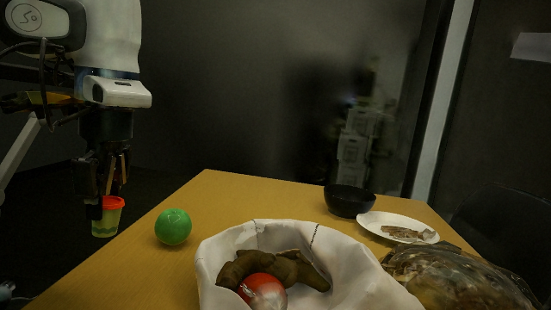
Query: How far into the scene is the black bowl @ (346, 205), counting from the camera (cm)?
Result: 104.1 cm
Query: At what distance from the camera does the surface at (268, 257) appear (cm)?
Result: 57.2 cm
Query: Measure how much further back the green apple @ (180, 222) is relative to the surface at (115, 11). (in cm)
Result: 29.0 cm
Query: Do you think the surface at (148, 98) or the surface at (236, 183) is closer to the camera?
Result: The surface at (148, 98)
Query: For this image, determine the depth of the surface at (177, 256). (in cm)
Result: 72.8 cm
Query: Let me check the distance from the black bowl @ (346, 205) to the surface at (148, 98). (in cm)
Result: 72.7 cm
